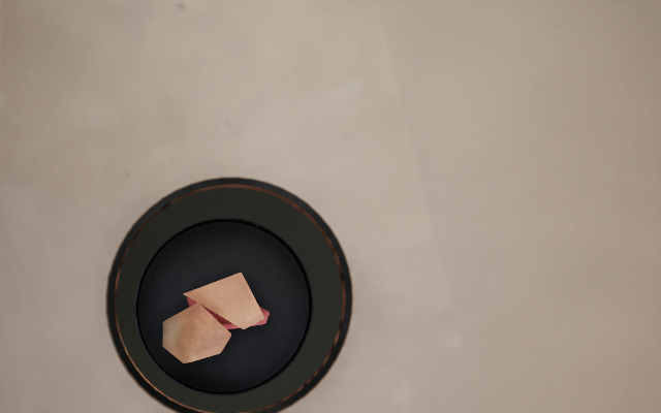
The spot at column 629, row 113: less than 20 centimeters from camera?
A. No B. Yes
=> A
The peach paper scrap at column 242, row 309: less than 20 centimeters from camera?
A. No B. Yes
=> A
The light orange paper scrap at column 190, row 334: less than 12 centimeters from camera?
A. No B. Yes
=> A
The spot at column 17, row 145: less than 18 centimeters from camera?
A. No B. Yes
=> A
